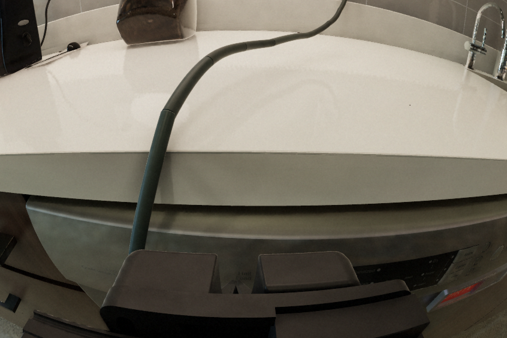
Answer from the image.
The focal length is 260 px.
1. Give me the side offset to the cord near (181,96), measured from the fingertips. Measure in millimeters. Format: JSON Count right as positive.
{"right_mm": -29}
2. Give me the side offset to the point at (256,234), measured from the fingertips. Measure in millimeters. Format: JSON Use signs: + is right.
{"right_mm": 12}
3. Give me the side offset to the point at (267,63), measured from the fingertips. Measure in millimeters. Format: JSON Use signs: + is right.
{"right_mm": 35}
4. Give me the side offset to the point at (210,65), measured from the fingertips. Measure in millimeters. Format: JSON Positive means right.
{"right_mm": -17}
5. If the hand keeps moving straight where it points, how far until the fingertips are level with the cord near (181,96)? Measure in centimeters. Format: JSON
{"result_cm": 2.3}
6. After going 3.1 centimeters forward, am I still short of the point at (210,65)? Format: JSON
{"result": true}
